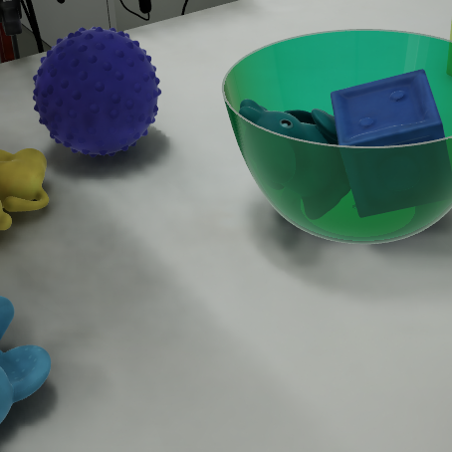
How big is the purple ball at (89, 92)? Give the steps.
Physical size ≈ 8.3 cm
Opposite edges: (32, 92), (161, 92)
Size in pixels = 161 - 32 = 129 px
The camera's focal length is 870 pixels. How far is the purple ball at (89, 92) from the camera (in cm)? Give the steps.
Depth = focal length · physical size / size in pixels = 870 · 8.3 / 129 = 56.0 cm
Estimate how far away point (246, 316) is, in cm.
43.8
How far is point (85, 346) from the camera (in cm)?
42.8
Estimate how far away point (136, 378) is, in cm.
40.5
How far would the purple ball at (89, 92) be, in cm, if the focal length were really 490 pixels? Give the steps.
Depth = focal length · physical size / size in pixels = 490 · 8.3 / 129 = 31.5 cm
